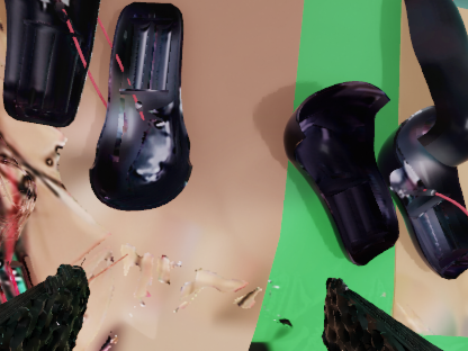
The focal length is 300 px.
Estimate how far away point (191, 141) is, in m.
0.234
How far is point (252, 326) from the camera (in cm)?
24.0
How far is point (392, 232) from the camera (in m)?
0.245
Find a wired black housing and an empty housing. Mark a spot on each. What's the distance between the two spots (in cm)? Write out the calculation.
Wired black housing: pixel (406, 172), depth ≈ 25.8 cm
Empty housing: pixel (342, 129), depth ≈ 24.2 cm
Gap in the image plane ≈ 7.1 cm
Depth gap = 25.8 - 24.2 = 1.6 cm
Distance = √(gap in the image plane² + depth gap²) = √(7.1² + 1.6²) = 7.3 cm
